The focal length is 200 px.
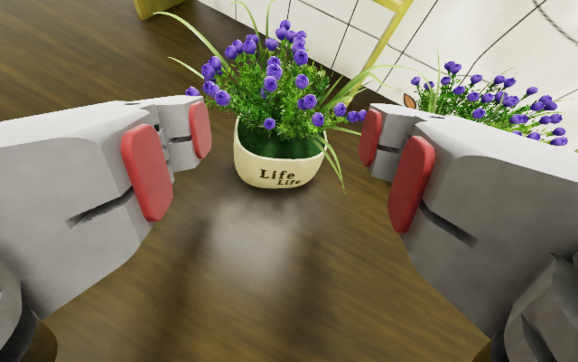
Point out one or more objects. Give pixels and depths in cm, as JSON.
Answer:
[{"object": "yellow wooden shelf", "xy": [396, 19], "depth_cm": 23.1}, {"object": "purple flowered plant", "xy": [266, 140], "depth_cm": 22.3}]

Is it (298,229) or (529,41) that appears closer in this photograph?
(298,229)

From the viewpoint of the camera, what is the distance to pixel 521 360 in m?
0.03

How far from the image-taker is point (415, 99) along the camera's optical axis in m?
0.42

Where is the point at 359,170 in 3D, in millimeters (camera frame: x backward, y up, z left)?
(-316, 16, -112)

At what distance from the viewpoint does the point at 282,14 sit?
1.322 feet

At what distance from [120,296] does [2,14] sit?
0.47 m

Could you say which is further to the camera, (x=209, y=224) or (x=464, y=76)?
(x=464, y=76)

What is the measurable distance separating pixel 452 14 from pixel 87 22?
583mm

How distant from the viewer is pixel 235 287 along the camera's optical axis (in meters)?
0.21

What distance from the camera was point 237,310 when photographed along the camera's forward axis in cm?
19.8

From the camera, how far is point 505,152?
43 mm

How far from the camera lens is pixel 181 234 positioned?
8.61 inches

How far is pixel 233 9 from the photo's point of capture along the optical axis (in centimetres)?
43.3

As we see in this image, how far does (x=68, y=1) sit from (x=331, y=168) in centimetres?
53.7

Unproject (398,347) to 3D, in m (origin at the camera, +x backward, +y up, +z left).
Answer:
(-0.215, -0.178, -0.118)

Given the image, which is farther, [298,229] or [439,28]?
[439,28]

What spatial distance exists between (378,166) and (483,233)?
6.9 cm
